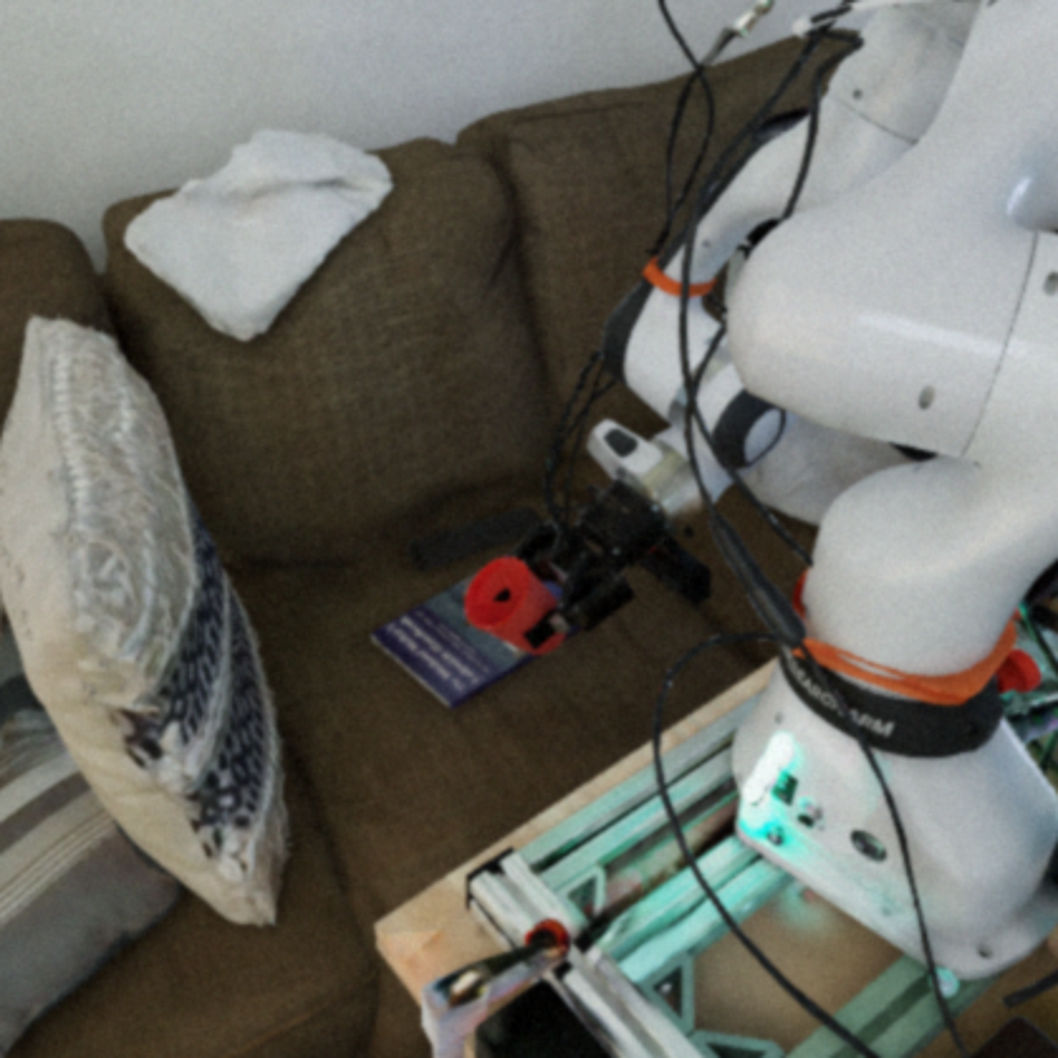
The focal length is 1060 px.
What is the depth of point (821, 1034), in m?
0.601
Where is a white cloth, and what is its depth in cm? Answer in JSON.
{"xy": [233, 243], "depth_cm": 122.5}
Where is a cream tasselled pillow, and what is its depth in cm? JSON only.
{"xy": [79, 612], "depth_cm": 69.9}
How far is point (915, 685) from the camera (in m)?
0.591
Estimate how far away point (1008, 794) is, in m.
0.623
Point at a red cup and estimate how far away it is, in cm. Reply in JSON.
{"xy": [526, 602], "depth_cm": 97.6}
